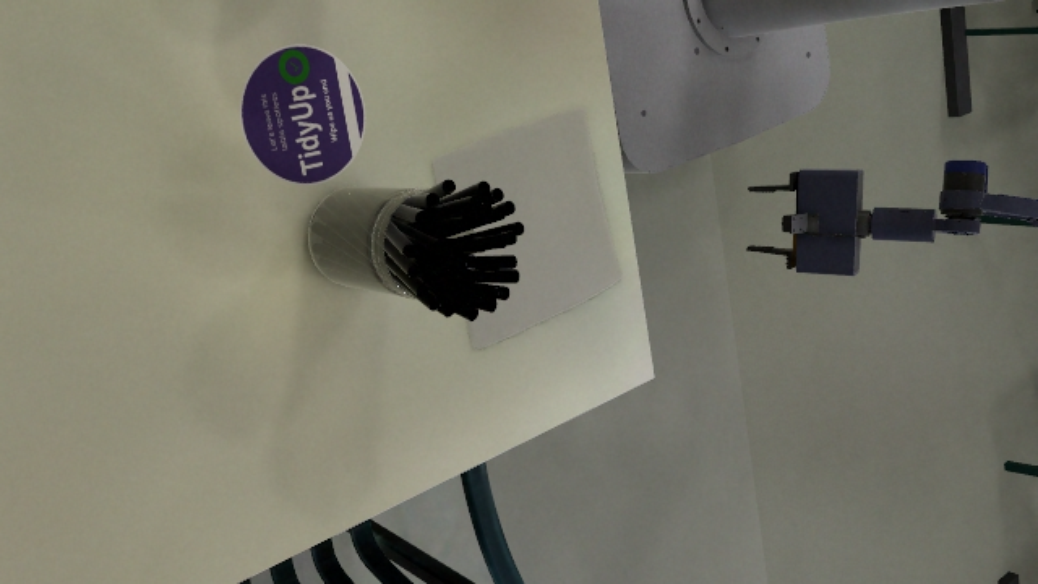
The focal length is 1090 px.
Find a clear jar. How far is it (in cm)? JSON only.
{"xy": [346, 249], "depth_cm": 93.8}
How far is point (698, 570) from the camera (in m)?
2.540
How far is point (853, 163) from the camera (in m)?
2.770
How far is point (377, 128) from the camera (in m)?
1.032
